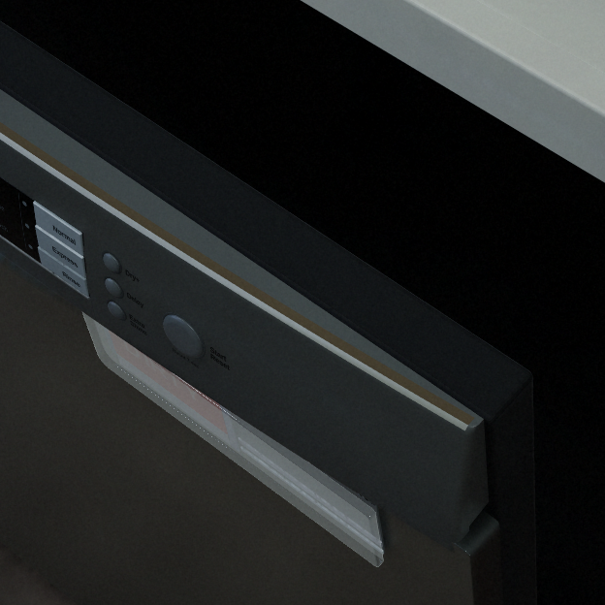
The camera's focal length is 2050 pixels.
Measured from the camera, point column 290, row 339 is eighty-four centimetres away.
As the crow flies, point column 337, row 293 to point column 290, row 339 is three centimetres.
The difference in camera distance, point column 441, row 170 minus point column 431, row 581, is ninety-four centimetres.
Between point column 337, row 293 and point column 2, row 270, the object deeper in the scene is point column 2, row 270.
The camera depth at point column 413, row 551 is ninety centimetres.
The distance from the camera to point column 275, row 255 is eighty-five centimetres.
The direct distance between point column 2, row 270 and point column 275, row 255 works out to twenty-three centimetres.
